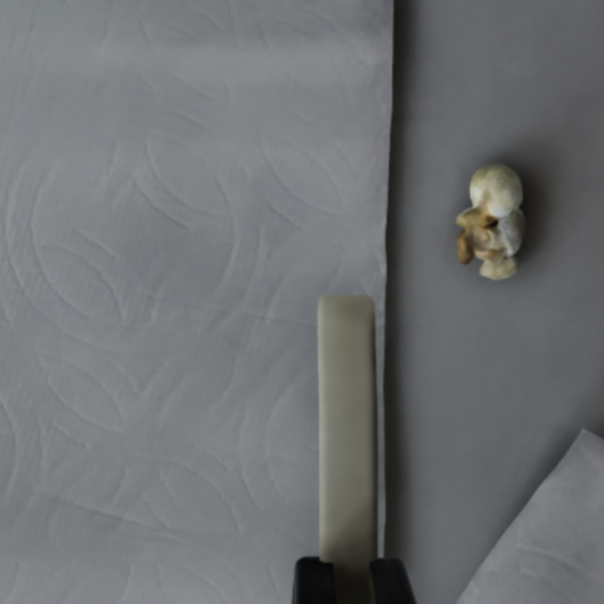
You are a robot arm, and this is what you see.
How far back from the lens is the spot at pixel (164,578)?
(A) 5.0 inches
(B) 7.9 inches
(B) 7.9 inches
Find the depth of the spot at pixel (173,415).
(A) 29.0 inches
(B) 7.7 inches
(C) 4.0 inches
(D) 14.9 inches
(B) 7.7 inches
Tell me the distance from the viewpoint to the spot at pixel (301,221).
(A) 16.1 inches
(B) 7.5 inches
(B) 7.5 inches
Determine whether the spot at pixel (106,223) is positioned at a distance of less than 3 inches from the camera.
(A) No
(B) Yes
(A) No
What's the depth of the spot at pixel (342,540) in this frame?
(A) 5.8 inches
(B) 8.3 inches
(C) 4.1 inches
(A) 5.8 inches
